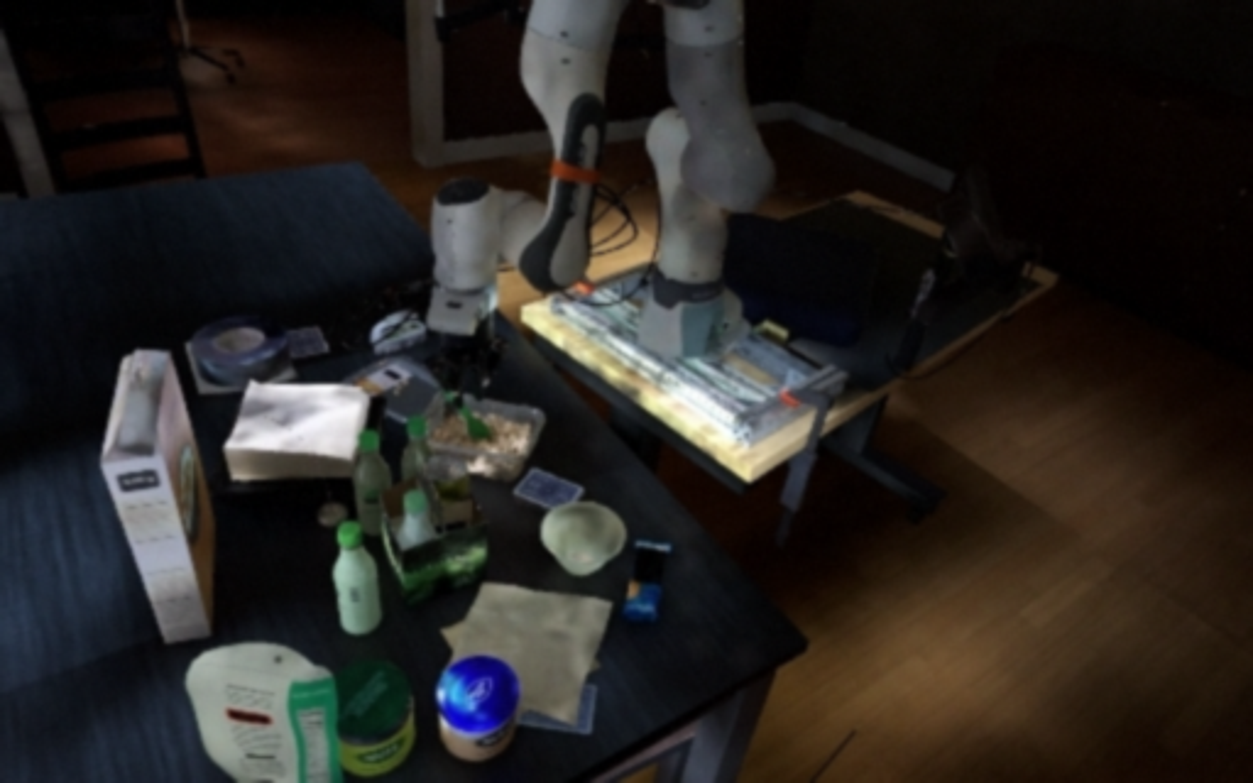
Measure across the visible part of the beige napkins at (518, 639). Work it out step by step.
Actual size ≈ 16.6 cm
Edge pixels: (465, 622), (589, 663)
Size in pixels = √((589 − 465)² + (663 − 622)²) = 131 px
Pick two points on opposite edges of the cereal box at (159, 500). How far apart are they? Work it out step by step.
Actual size ≈ 33.9 cm
Edge pixels: (123, 360), (196, 638)
Size in pixels = √((196 − 123)² + (638 − 360)²) = 287 px
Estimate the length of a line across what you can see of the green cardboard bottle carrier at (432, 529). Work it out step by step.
Actual size ≈ 16.2 cm
Edge pixels: (413, 476), (455, 591)
Size in pixels = √((455 − 413)² + (591 − 476)²) = 122 px
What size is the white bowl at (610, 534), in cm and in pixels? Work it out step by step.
Actual size ≈ 10.4 cm
Edge pixels: (555, 506), (609, 560)
Size in pixels = √((609 − 555)² + (560 − 506)²) = 76 px
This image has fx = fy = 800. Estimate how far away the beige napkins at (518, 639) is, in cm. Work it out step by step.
Distance = focal length × actual size / size in pixels = 800 × 16.6 / 131 = 101.4 cm
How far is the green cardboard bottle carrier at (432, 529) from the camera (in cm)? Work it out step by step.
Distance = focal length × actual size / size in pixels = 800 × 16.2 / 122 = 106.2 cm
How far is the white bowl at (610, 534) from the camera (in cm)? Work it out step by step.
Distance = focal length × actual size / size in pixels = 800 × 10.4 / 76 = 109.5 cm
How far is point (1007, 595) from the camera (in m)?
2.17
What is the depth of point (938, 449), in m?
2.66
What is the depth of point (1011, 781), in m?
1.74
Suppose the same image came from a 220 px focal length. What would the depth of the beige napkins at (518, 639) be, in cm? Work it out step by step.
Distance = focal length × actual size / size in pixels = 220 × 16.6 / 131 = 27.9 cm
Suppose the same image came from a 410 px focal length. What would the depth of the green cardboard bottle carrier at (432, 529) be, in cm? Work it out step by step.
Distance = focal length × actual size / size in pixels = 410 × 16.2 / 122 = 54.4 cm
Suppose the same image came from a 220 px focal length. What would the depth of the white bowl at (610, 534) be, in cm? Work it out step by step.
Distance = focal length × actual size / size in pixels = 220 × 10.4 / 76 = 30.1 cm
